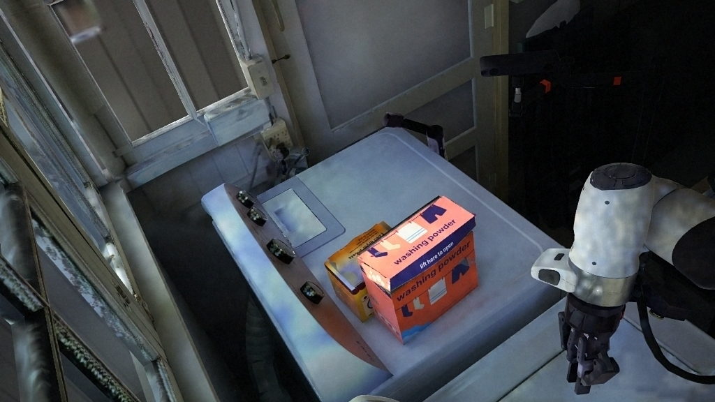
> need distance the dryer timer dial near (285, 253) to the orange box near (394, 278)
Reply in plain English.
The straight-line distance between the dryer timer dial near (285, 253) and the orange box near (394, 278) is 0.32 m.
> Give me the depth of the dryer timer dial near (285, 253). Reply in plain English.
The z-distance from the camera to the dryer timer dial near (285, 253) is 1.24 m.
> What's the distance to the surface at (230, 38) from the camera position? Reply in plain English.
As far as I can tell, the surface at (230, 38) is 1.49 m from the camera.
